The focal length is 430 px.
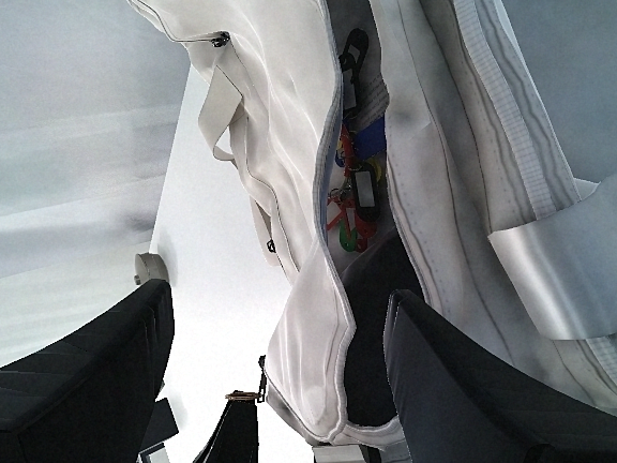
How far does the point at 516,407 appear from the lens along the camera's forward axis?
0.214 ft

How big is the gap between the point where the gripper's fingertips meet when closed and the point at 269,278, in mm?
520

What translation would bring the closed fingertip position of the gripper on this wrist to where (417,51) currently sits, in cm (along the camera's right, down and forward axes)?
(4.5, -8.6, 3.2)

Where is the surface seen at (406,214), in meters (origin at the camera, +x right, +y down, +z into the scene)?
(0.034, -0.006, 0.151)

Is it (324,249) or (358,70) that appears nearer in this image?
(324,249)

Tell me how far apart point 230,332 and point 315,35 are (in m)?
0.726

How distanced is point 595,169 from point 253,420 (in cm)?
27.3

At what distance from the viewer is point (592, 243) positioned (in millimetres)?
129

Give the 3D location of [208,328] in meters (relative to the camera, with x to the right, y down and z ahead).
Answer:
(-0.221, 0.214, 0.934)

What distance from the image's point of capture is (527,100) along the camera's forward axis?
0.138 meters

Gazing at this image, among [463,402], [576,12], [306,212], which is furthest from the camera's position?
[306,212]

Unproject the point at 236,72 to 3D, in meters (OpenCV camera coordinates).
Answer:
(-0.065, -0.142, 0.379)

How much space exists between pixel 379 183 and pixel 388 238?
0.054m

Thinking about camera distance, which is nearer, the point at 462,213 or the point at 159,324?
the point at 159,324

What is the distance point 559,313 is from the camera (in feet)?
0.446

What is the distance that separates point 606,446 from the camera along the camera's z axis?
0.054m

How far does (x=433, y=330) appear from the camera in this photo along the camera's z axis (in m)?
0.094

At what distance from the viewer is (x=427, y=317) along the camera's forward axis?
0.327 feet

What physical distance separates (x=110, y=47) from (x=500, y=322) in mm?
682

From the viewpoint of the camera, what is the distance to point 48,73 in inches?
24.67

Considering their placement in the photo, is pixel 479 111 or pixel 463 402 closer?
pixel 463 402

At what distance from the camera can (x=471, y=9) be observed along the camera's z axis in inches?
5.49

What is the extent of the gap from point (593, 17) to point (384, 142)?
13.2cm

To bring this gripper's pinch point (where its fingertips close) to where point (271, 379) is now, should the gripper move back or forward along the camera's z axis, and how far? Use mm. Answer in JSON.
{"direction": "forward", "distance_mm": 156}

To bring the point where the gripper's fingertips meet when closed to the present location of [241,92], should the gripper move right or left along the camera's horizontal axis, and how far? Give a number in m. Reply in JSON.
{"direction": "left", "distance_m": 0.055}

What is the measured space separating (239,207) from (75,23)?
0.341 metres

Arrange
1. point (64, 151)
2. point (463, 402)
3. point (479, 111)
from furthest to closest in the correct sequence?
point (64, 151), point (479, 111), point (463, 402)
